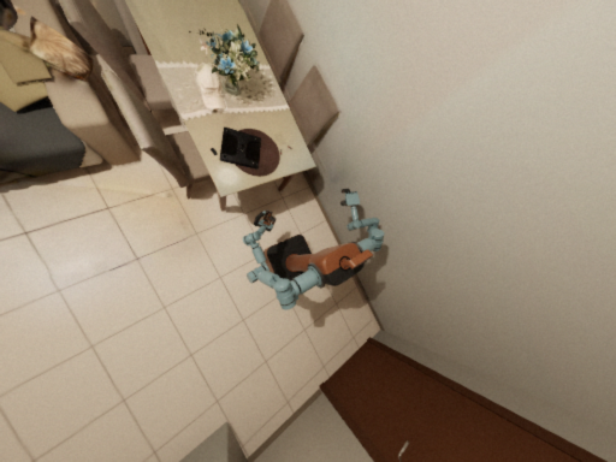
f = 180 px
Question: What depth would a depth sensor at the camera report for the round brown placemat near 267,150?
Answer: About 1.5 m from the camera.

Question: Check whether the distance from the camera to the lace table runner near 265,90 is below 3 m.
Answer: Yep

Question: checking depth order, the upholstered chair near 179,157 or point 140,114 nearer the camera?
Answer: Looks like point 140,114.

